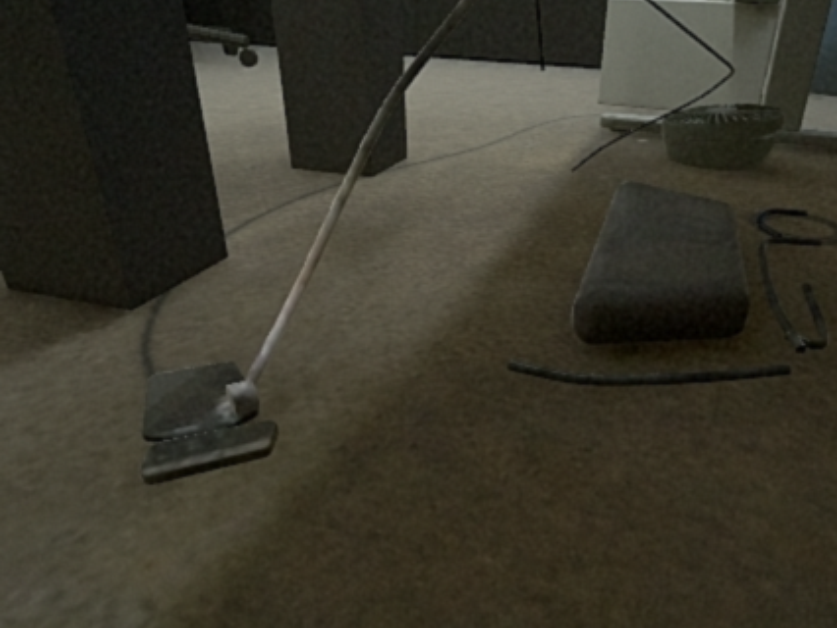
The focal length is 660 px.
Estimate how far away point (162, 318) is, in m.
0.58
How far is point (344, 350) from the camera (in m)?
0.55
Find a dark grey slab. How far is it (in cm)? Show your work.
Pixel: (643, 248)
Edge pixels: (589, 262), (742, 262)
Size in pixels = 742 - 589 = 153 px
Actual size: about 14.6 cm
Distance = focal length * actual size / size in pixels = 660 * 14.6 / 153 = 63.0 cm
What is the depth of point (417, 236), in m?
0.79
